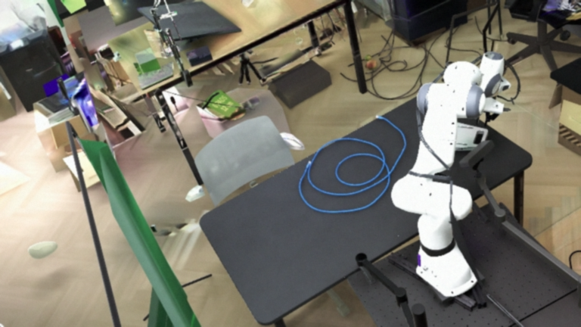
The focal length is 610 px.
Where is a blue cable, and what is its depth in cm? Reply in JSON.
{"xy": [377, 116], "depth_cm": 292.3}
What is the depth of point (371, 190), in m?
2.598
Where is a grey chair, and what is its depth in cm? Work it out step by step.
Location: (247, 151)
Edge pixels: (202, 178), (286, 132)
Apparent span = sqrt((286 - 202)^2 + (178 - 132)^2) = 96 px
True span: about 50.2 cm
Depth = focal length * true span / apparent span = 610 * 50.2 / 96 = 319.0 cm
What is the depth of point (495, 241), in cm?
223.4
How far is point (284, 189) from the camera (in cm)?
273.3
